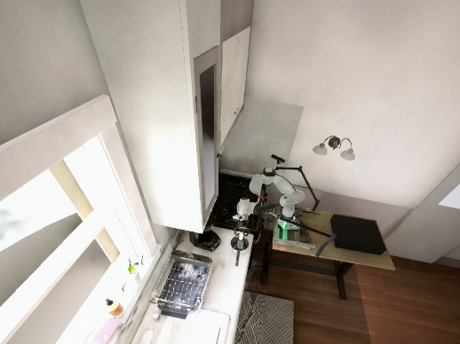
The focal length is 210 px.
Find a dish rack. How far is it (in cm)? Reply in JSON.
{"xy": [182, 299], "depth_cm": 147.1}
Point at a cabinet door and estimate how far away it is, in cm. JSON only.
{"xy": [202, 61], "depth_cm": 78.1}
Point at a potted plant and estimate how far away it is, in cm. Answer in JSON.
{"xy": [131, 278], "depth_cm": 118.3}
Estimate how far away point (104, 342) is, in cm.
103.7
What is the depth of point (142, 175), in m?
1.067
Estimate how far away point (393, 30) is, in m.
1.482
